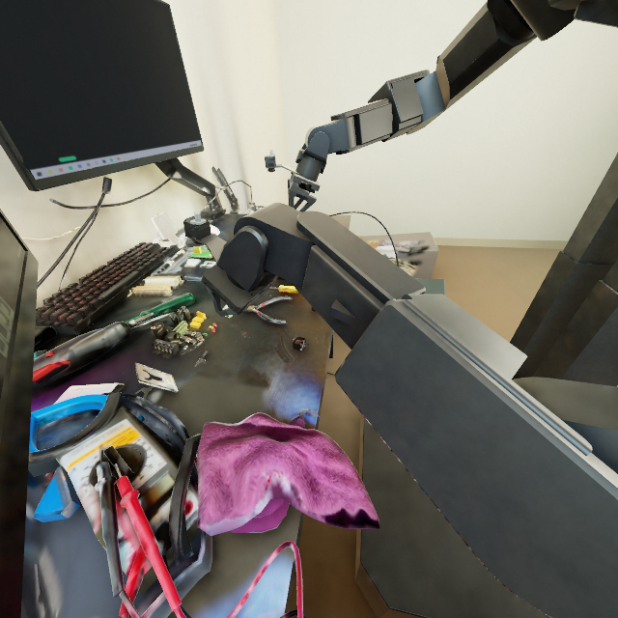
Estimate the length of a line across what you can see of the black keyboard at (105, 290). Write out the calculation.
Physical span ≈ 34.7 cm
Edge pixels: (46, 326), (177, 247)
Span in pixels = √((177 - 46)² + (326 - 247)²) = 153 px
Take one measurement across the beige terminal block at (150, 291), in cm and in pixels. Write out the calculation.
Physical span ≈ 8.7 cm
Edge pixels: (133, 291), (173, 291)
Span in pixels = 173 - 133 = 40 px
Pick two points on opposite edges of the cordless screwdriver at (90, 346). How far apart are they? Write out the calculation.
Physical span ≈ 4.5 cm
Edge pixels: (84, 334), (96, 359)
Span in pixels = √((96 - 84)² + (359 - 334)²) = 28 px
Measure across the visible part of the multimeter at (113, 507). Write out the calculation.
Physical span ≈ 11.2 cm
Edge pixels: (34, 512), (169, 504)
Span in pixels = √((169 - 34)² + (512 - 504)²) = 135 px
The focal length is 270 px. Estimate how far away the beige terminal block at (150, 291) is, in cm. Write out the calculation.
Depth = focal length · physical span / span in pixels = 270 · 8.7 / 40 = 58.7 cm
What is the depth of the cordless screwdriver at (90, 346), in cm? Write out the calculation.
Depth = focal length · physical span / span in pixels = 270 · 4.5 / 28 = 43.4 cm
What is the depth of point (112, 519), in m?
0.213
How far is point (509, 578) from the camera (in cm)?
13.2
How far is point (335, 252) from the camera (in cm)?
23.8
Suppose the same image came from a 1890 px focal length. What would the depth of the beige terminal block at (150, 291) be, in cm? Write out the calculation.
Depth = focal length · physical span / span in pixels = 1890 · 8.7 / 40 = 411.1 cm
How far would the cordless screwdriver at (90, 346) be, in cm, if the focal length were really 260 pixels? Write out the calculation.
Depth = focal length · physical span / span in pixels = 260 · 4.5 / 28 = 41.8 cm
